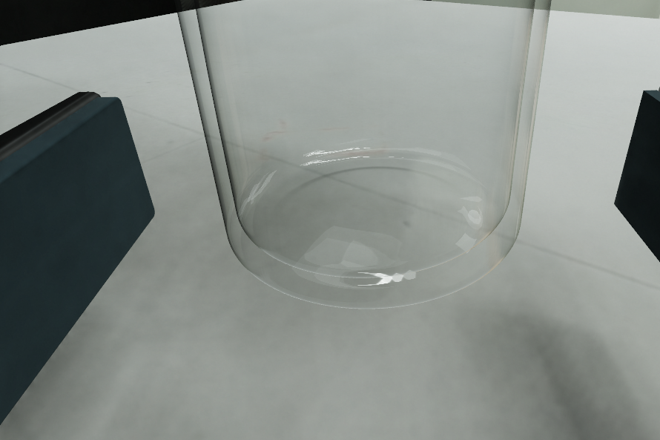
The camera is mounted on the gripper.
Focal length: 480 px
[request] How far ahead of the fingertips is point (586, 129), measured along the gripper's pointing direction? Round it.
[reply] 9 centimeters.
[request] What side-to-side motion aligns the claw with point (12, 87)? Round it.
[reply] Left 18 centimeters.
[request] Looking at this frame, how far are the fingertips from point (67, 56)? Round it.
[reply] 30 centimeters.
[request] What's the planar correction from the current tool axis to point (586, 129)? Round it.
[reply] Right 8 centimeters; down 4 centimeters.
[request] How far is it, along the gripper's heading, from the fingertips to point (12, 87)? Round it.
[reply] 16 centimeters.
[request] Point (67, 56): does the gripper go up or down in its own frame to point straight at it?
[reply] Down.
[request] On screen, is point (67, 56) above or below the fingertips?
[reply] Above.
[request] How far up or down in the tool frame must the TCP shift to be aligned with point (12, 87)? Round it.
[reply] Down 4 centimeters.
